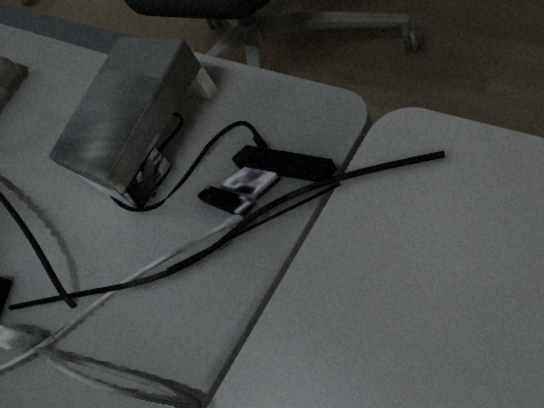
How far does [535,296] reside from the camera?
12.44 inches

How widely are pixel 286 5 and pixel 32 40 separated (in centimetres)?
87.4

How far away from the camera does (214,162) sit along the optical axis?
480 mm

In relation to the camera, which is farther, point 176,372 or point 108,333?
point 108,333

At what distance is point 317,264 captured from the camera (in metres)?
0.387

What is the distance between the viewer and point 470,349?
0.316 m

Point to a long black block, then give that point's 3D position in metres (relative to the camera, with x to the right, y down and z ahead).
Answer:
(305,162), at (0.029, -0.036, 0.414)

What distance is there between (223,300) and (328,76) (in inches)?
45.25

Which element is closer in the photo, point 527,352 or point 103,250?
point 527,352

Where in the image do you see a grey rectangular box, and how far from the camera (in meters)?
[157,80], 0.457 meters

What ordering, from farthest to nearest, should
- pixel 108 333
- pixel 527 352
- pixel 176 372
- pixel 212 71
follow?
pixel 212 71 > pixel 108 333 > pixel 176 372 > pixel 527 352

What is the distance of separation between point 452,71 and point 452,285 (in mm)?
1080

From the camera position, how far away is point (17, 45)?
2.438 ft

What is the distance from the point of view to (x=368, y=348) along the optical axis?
13.46 inches

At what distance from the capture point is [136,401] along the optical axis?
39.4 centimetres

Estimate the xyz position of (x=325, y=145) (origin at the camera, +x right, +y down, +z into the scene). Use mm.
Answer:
(49, -53, 437)

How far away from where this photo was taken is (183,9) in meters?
1.149

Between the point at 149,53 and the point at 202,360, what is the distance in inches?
12.16

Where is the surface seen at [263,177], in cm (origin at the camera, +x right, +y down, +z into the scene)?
(-0.8, -2.4, 43.3)
